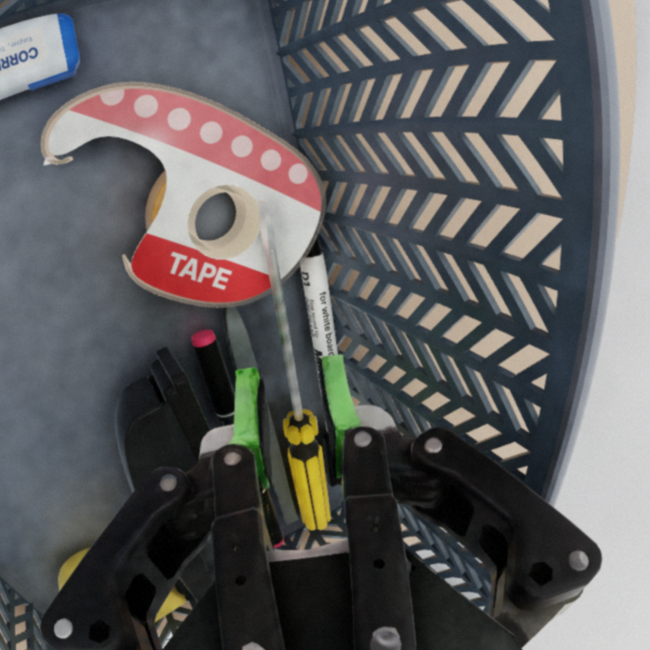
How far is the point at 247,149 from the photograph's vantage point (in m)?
0.128

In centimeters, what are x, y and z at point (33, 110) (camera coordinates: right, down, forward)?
(-9.4, -7.5, 10.8)

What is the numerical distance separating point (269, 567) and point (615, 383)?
1594 mm

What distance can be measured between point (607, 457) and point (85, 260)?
1688 millimetres

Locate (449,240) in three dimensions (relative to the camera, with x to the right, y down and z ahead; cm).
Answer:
(3.4, -2.4, 11.4)

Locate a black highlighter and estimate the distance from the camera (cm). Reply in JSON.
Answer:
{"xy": [213, 383], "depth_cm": 16.7}

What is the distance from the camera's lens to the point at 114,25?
0.111 m

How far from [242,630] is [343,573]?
2.6cm

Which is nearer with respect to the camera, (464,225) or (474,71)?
(474,71)

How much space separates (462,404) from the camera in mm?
134

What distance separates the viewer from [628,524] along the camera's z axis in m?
1.182

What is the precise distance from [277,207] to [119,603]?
0.126 meters

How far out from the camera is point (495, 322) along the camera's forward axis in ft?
0.361

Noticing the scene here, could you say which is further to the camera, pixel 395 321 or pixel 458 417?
pixel 458 417

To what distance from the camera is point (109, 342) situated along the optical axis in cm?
14.9

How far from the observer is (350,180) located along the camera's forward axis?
0.466ft

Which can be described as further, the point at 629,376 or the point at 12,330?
the point at 629,376

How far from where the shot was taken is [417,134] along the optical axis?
0.353ft
